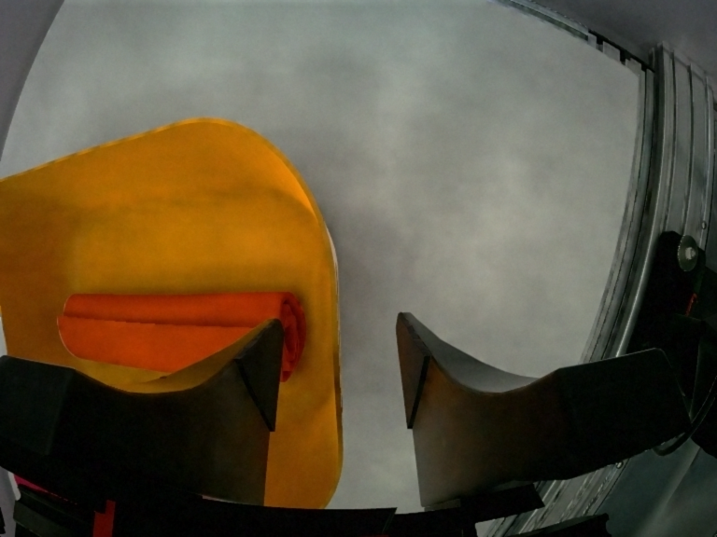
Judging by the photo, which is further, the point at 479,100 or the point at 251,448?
the point at 479,100

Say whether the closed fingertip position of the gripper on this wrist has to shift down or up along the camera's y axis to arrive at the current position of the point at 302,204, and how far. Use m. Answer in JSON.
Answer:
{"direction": "up", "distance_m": 0.060}

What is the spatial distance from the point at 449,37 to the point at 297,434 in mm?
328

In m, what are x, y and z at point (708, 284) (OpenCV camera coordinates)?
(0.354, 0.017, 0.223)

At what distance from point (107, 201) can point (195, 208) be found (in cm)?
8.1

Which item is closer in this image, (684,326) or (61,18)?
(684,326)

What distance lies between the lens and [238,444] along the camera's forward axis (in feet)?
0.291

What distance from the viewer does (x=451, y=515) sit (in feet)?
0.203

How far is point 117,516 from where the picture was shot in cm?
2.3

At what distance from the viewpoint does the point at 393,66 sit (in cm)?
23.8

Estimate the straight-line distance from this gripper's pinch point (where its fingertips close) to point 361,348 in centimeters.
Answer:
12.1

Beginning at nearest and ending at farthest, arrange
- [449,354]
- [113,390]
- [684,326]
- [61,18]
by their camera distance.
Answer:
1. [113,390]
2. [449,354]
3. [684,326]
4. [61,18]

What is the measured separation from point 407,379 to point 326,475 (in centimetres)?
7.4

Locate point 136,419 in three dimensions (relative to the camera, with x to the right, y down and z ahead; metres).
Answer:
(-0.037, 0.025, 0.046)

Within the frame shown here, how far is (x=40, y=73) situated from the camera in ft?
0.856

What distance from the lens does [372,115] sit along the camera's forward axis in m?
0.242

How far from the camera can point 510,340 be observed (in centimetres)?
24.7

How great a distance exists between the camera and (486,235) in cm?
24.3

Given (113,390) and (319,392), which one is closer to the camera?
(113,390)

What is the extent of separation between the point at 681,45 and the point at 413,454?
50.6 cm

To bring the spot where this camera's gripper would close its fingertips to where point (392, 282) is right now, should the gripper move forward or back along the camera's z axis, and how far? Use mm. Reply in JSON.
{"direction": "forward", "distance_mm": 108}

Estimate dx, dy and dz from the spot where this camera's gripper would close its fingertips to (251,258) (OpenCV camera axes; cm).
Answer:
(-7.2, -2.5, 11.2)

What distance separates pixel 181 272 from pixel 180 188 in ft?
0.240

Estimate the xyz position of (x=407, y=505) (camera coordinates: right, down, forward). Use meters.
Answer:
(0.045, 0.216, 0.263)

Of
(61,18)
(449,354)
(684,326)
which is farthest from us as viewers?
(61,18)

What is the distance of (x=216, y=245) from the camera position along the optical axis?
0.255 meters
